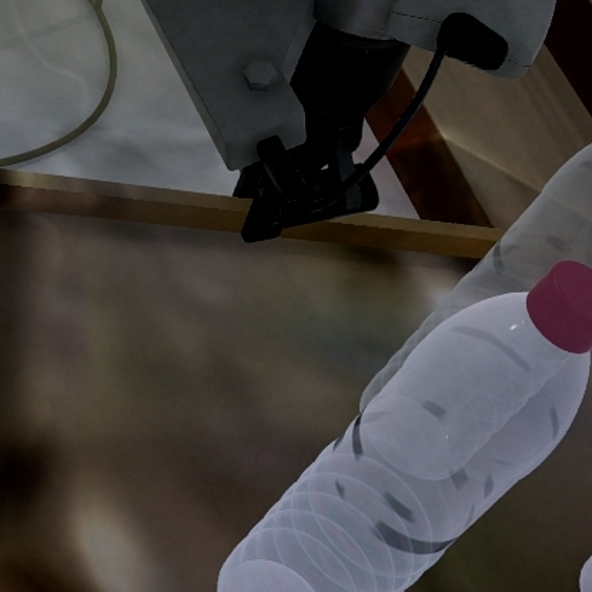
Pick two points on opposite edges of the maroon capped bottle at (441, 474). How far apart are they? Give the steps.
Real size ≈ 5.9 cm
Edge pixels: (369, 403), (481, 514)
Size in pixels = sqrt((481 - 369)^2 + (514 - 403)^2) = 158 px
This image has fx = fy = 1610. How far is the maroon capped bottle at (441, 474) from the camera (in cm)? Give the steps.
Depth = focal length * real size / size in pixels = 1610 * 5.9 / 158 = 60.1 cm
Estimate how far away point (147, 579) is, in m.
0.67
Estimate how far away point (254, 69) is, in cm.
65.0
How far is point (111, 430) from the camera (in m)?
0.71
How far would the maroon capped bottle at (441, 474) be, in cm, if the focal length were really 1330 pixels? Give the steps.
Depth = focal length * real size / size in pixels = 1330 * 5.9 / 158 = 49.7 cm
